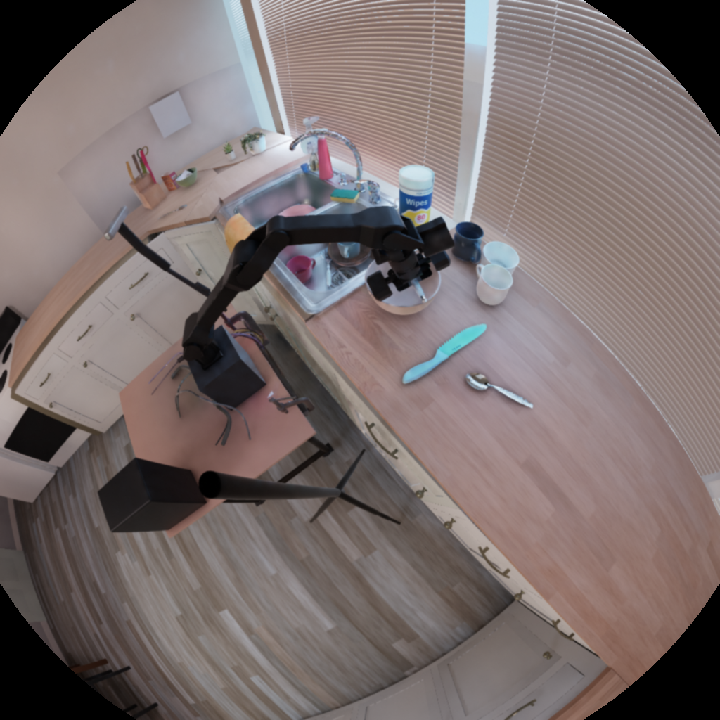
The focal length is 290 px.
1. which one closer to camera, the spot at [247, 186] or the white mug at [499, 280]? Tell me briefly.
Closer: the white mug at [499, 280]
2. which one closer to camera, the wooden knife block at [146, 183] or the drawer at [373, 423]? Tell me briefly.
Closer: the drawer
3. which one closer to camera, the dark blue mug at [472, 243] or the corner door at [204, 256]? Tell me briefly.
Closer: the dark blue mug
